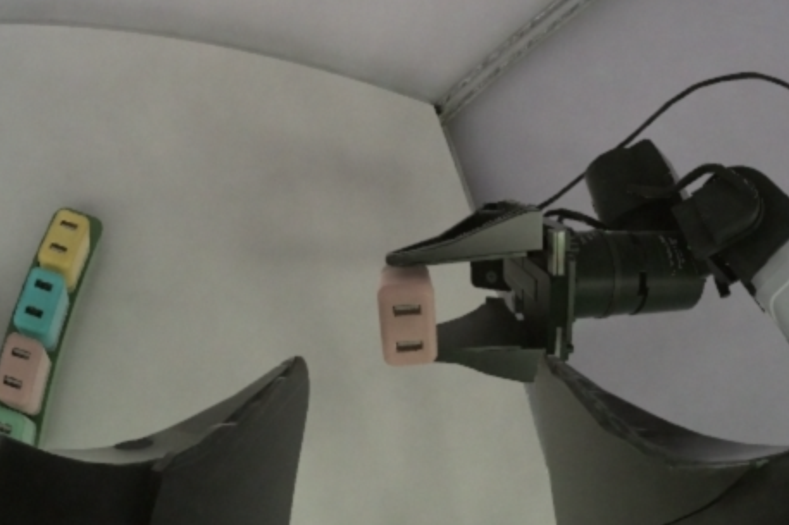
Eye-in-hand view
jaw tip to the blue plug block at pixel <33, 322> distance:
0.235m
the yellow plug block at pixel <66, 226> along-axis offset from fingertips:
0.105m
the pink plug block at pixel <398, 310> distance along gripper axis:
0.053m
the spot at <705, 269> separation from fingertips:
0.189m
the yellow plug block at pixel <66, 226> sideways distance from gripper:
0.232m to the left
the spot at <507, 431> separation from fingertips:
0.425m
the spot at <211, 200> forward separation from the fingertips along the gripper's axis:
0.244m
